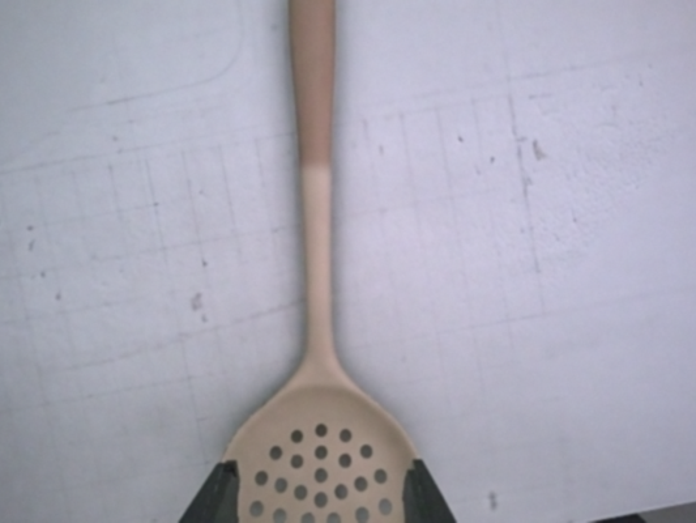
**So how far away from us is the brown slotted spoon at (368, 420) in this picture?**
roughly 0.207 metres

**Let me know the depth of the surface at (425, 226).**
roughly 0.214 metres

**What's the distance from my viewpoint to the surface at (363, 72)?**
roughly 0.208 metres

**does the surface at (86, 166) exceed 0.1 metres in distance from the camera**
yes

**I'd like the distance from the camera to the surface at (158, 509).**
roughly 0.213 metres

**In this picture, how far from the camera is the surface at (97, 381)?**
roughly 0.209 metres

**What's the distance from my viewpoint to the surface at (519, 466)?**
roughly 0.222 metres

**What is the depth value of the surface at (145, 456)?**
roughly 0.212 metres

